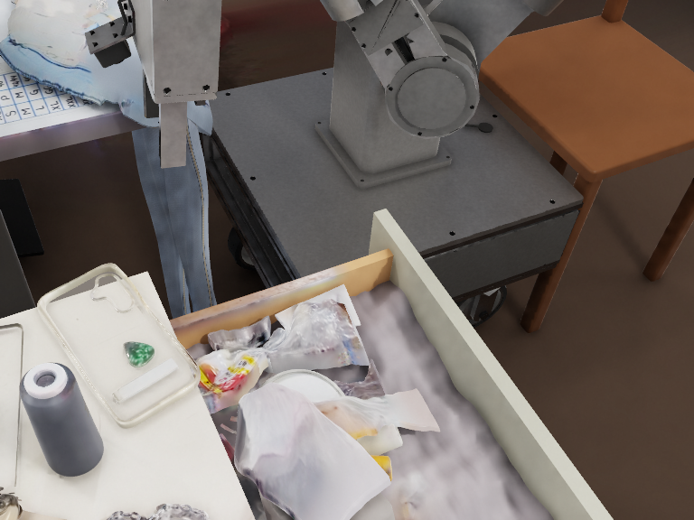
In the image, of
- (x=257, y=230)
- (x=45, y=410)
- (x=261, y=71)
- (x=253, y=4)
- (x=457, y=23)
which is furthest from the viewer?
(x=253, y=4)

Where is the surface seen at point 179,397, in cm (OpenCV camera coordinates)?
(-14.5, 11.9, 64.8)

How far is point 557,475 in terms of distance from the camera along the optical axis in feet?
2.149

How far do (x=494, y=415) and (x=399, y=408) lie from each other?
0.097m

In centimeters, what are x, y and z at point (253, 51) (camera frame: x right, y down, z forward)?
(-28.2, -63.1, 226.5)

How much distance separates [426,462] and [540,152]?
1.474 m

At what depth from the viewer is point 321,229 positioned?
1.187 meters

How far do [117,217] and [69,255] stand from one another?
0.150 m

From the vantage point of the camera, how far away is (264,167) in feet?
4.199

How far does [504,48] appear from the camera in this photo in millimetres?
1508

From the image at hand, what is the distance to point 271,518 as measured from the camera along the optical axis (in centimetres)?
62.1

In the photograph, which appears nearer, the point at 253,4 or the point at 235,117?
the point at 235,117

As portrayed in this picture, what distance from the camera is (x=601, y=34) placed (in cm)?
157.2

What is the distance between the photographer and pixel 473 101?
0.611m

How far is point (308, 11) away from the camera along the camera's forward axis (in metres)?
2.448

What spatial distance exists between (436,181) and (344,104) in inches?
8.04

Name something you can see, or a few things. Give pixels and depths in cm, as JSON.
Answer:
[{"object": "small white strip", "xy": [165, 366], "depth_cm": 66.7}, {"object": "white plastic bag", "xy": [304, 450], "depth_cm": 61.9}, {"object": "clear phone case", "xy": [69, 311], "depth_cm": 70.4}, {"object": "dark gray thread cone", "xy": [48, 394], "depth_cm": 52.1}]

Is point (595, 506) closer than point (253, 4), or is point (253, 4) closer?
point (595, 506)
